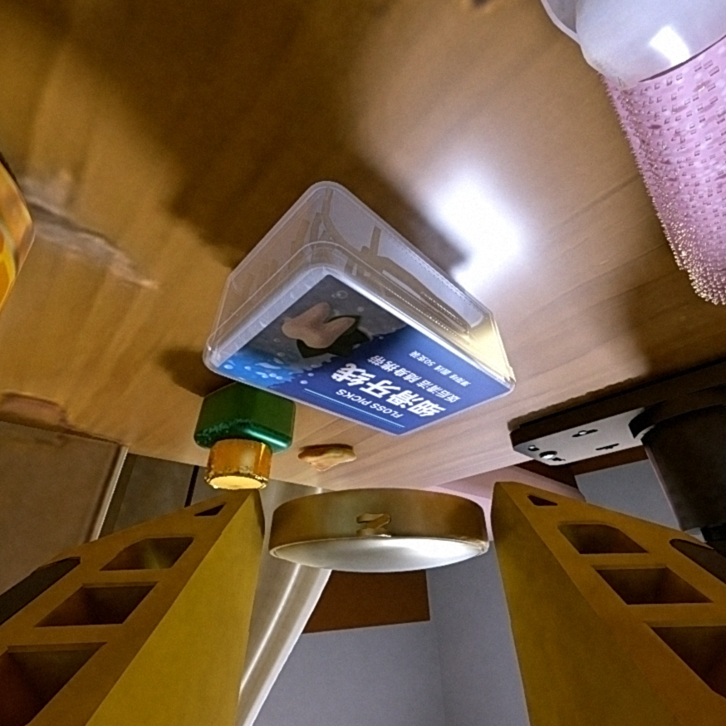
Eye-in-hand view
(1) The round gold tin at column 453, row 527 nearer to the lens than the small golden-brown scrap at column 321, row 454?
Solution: yes
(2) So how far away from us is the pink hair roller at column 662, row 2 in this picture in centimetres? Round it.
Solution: 5 centimetres
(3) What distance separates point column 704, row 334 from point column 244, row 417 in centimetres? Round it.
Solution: 21 centimetres
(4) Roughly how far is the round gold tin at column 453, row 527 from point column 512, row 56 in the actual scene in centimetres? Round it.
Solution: 10 centimetres
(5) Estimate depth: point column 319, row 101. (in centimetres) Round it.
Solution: 8 centimetres
